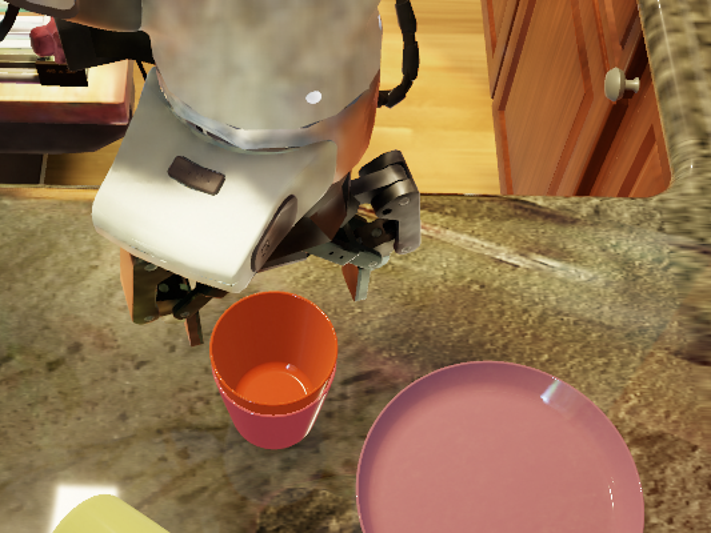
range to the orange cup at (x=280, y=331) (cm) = 70.3
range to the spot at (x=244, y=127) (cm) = 39.1
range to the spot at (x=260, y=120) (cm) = 38.7
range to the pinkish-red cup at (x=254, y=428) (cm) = 67.6
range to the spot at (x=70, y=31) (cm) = 46.8
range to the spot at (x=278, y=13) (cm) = 34.2
